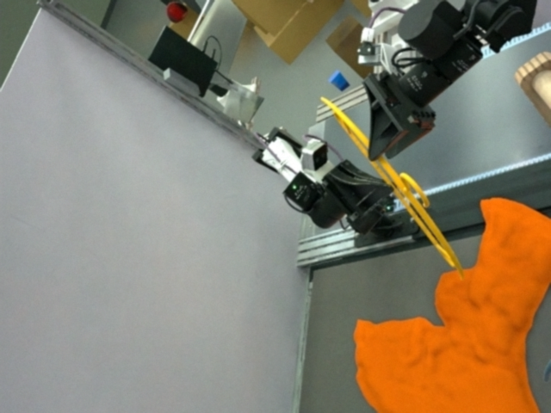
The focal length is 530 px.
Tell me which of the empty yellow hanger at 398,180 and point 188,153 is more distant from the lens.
Point 188,153.
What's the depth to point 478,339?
Approx. 110.0 centimeters.
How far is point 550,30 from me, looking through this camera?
Approx. 132.1 centimeters.
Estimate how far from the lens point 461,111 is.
Approx. 141.2 centimeters.
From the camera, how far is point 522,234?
Approx. 112.8 centimeters.
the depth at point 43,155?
Approx. 112.6 centimeters.
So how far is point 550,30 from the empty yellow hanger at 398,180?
Approx. 82.4 centimeters.
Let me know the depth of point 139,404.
Approx. 112.9 centimeters.
